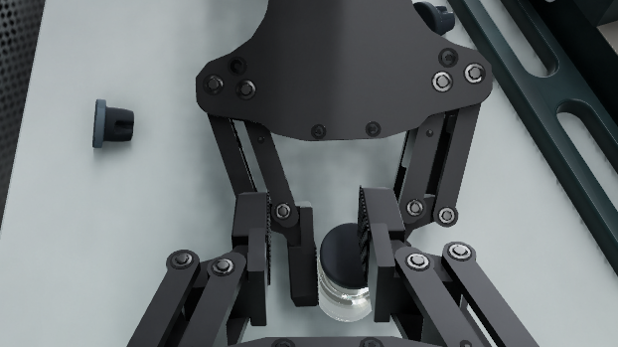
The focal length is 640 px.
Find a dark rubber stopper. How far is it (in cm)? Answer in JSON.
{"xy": [121, 127], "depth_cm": 24.4}
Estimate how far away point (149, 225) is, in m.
0.23
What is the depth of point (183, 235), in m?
0.23
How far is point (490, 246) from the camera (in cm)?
22.2
